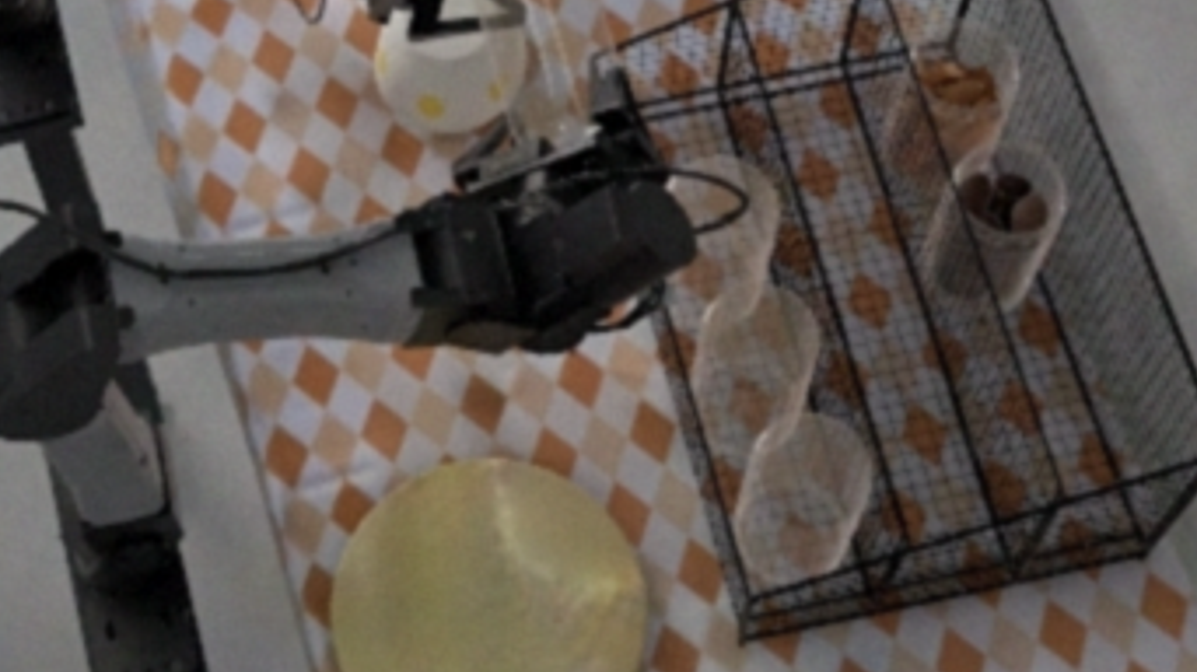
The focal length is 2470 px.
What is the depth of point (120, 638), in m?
1.72
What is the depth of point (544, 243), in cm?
144.9
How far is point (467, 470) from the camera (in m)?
1.75
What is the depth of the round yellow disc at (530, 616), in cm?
169.9
